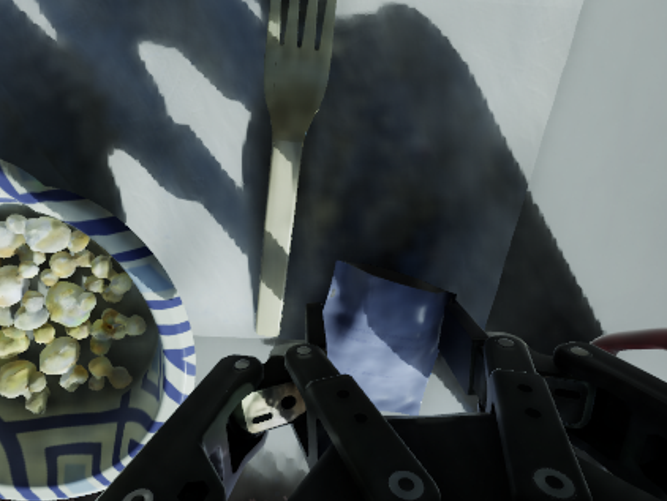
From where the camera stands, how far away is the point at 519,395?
0.093m

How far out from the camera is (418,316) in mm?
149

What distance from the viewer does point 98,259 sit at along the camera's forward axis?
0.533 ft

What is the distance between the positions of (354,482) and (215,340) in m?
0.127

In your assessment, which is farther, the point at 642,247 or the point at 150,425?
the point at 642,247

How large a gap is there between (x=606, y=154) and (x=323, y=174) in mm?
118

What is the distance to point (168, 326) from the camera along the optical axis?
0.142 m

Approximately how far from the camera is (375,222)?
0.176 m

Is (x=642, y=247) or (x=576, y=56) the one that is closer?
(x=576, y=56)

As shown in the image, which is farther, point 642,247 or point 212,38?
point 642,247

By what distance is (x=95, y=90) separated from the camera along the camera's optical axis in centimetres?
15.1

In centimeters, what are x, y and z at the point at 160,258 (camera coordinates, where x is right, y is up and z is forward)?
(-7.7, -0.4, 17.4)

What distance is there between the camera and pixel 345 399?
0.092m

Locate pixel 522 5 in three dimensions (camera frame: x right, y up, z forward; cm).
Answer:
(6.8, 8.9, 15.5)

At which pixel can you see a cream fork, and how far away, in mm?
(291, 86), 155 mm

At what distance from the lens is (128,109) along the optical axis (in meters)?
0.155

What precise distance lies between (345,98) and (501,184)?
0.074 metres

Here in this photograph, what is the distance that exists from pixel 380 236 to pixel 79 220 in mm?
115
